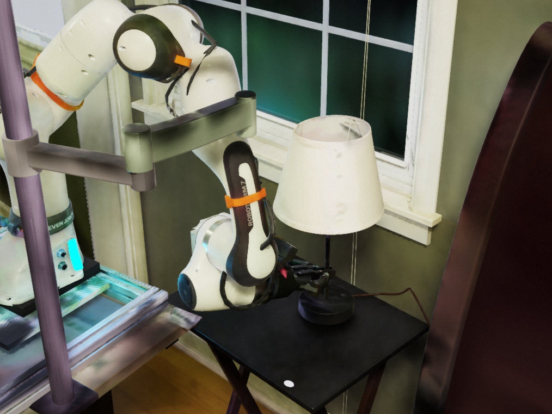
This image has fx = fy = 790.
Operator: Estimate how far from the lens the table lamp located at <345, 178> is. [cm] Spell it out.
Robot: One hundred fifty centimetres
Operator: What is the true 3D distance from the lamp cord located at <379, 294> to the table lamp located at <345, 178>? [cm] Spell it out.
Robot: Thirty-six centimetres
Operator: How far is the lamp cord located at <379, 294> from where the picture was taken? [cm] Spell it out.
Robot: One hundred seventy-five centimetres
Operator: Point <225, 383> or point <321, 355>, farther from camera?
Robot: Point <225, 383>
